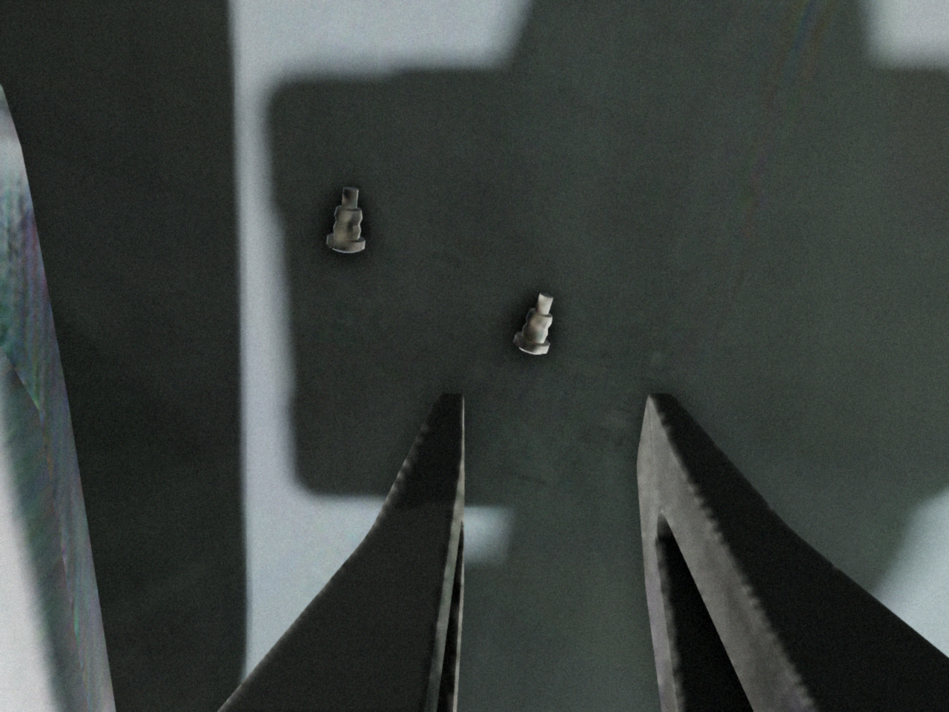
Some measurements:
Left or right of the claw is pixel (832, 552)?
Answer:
Right.
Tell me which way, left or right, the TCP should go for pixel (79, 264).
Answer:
Left.
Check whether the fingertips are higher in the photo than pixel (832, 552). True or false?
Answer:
True.
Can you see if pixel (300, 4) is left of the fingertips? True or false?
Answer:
True.
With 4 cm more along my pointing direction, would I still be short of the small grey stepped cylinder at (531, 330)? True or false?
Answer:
False.
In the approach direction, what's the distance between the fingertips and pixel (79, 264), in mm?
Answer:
Approximately 23 mm.
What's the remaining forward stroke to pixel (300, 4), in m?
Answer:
Approximately 0.031 m.
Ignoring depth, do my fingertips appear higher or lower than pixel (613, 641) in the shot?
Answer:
Higher.
